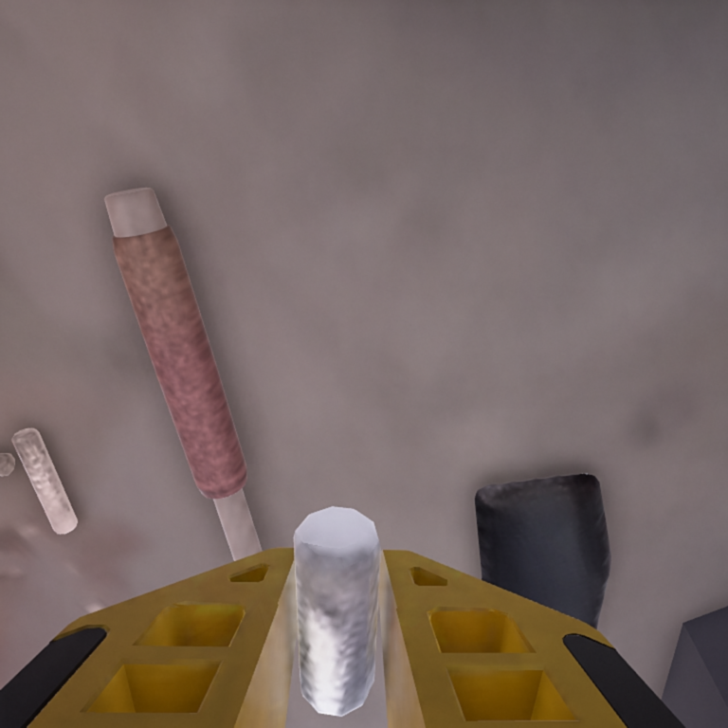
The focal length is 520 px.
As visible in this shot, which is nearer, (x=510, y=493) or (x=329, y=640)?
(x=329, y=640)

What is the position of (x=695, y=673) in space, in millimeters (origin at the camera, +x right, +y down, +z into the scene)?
(137, 128, 214)

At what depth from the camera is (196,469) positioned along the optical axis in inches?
6.44

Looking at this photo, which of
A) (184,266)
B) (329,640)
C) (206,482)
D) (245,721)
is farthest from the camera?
(206,482)

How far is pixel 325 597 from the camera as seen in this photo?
0.078m

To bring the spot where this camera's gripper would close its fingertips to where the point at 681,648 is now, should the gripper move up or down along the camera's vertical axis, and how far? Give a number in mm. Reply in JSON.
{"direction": "down", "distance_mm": 86}

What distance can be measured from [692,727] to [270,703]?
0.784ft

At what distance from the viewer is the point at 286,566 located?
0.083 metres

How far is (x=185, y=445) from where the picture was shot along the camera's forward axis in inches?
6.30

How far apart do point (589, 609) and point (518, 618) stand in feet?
0.535

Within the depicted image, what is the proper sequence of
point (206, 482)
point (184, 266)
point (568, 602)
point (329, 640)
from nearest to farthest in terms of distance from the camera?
point (329, 640) < point (184, 266) < point (206, 482) < point (568, 602)

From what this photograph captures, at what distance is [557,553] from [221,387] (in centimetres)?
13.1

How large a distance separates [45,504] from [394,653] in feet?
0.520

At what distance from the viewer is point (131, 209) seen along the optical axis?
0.129m

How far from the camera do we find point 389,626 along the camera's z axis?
81mm

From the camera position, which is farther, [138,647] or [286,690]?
[286,690]

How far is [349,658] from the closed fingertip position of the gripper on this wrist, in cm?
1.5

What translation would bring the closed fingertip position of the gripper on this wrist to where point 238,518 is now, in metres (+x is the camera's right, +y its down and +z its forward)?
(-0.038, 0.015, 0.083)

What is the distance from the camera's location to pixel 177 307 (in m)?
0.141

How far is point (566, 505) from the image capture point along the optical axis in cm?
17.9

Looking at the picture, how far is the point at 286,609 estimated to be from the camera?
0.080 metres

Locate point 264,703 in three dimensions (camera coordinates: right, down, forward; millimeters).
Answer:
(-12, 42, 64)

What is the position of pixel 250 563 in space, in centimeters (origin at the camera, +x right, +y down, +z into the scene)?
(-1.8, 3.2, 8.4)

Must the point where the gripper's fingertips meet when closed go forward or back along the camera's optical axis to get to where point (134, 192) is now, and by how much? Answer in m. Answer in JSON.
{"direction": "forward", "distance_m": 0.034}
